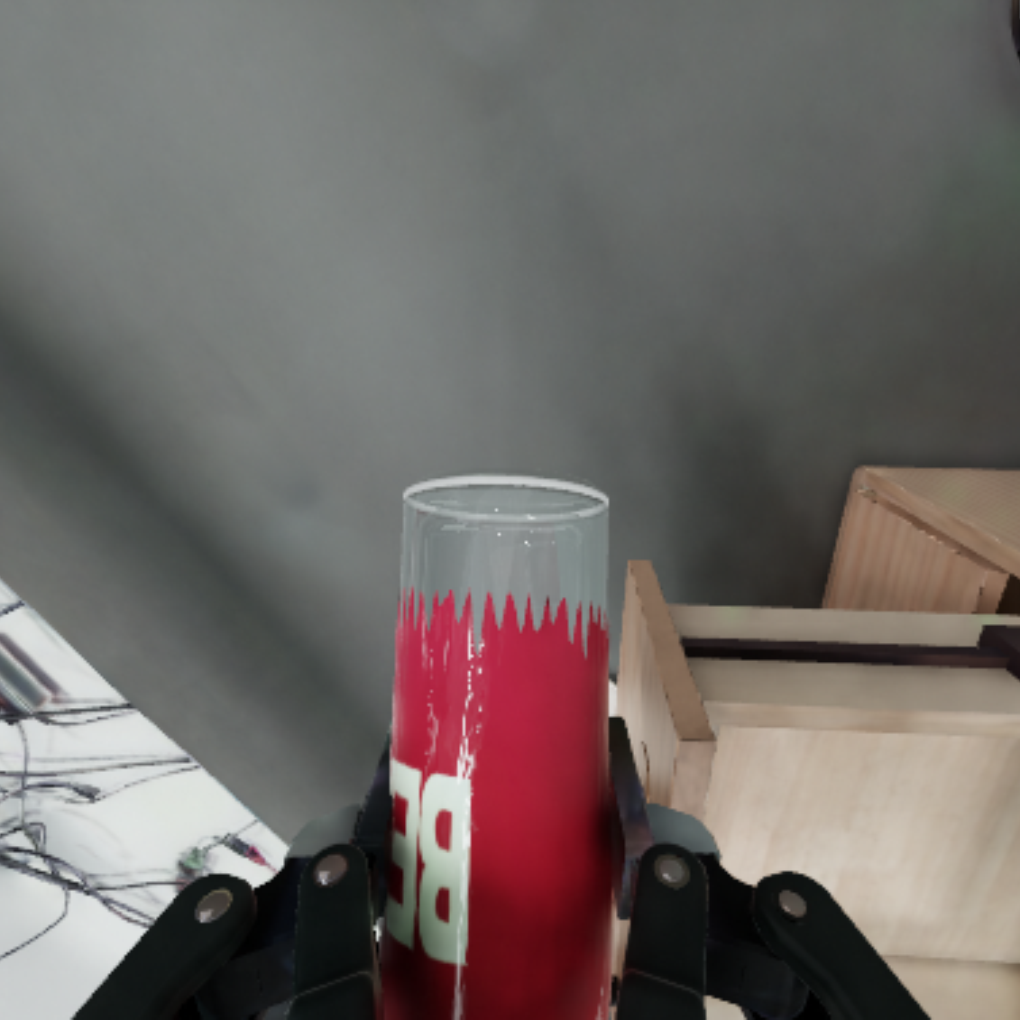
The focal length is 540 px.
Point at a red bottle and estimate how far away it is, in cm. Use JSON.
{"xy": [526, 877], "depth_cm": 10.1}
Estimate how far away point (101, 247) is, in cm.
42.0
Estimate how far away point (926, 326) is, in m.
0.44
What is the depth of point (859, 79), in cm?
38.2
